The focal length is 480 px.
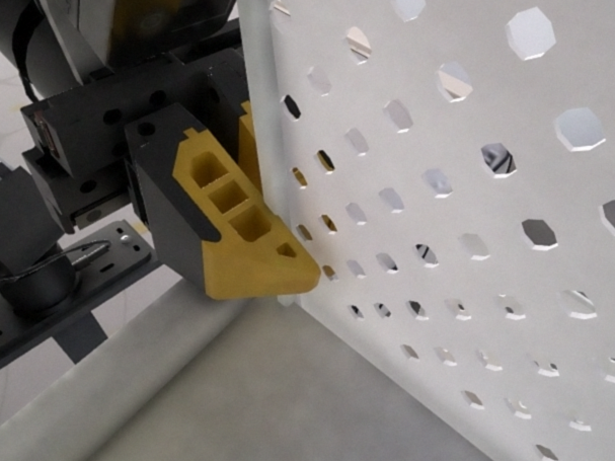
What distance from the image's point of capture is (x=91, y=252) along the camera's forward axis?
56.0 cm

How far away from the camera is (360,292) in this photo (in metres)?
0.169

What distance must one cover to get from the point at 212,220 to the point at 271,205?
0.020 m

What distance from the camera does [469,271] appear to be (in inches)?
4.63

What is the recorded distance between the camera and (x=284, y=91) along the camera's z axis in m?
0.134

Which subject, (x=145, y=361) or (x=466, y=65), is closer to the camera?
(x=466, y=65)

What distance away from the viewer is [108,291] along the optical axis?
540mm

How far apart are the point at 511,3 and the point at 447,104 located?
25mm

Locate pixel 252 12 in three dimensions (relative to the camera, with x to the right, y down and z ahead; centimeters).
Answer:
(-1.3, -5.3, 11.6)

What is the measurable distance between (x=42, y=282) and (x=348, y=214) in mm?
428

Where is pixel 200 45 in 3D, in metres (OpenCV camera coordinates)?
(-0.040, -0.071, 0.186)

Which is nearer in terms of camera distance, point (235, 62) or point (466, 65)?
point (466, 65)

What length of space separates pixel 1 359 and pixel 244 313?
15.69 inches

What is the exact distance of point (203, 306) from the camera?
0.610 ft

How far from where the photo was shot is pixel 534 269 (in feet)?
0.330

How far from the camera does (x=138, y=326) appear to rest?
18.1 cm

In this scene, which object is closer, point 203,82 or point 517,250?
point 517,250
